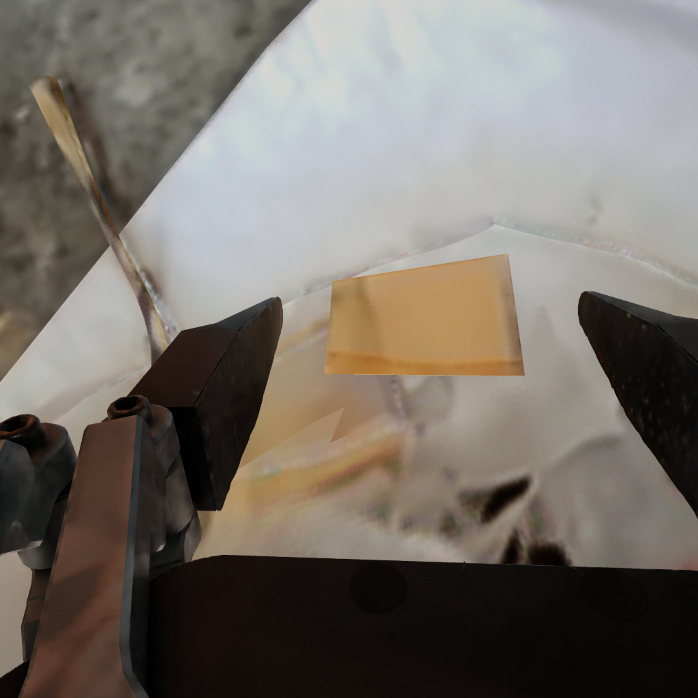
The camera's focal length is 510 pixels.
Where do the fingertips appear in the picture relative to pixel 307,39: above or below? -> below
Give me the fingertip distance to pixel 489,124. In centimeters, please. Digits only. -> 8.4
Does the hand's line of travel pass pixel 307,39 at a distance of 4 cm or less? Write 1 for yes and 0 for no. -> 0
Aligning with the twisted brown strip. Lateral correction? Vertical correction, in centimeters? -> left: 13.0, up: 4.1
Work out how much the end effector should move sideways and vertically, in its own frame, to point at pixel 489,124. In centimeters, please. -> right: 2.4, up: 3.6
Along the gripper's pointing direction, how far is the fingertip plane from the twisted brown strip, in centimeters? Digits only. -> 6.9
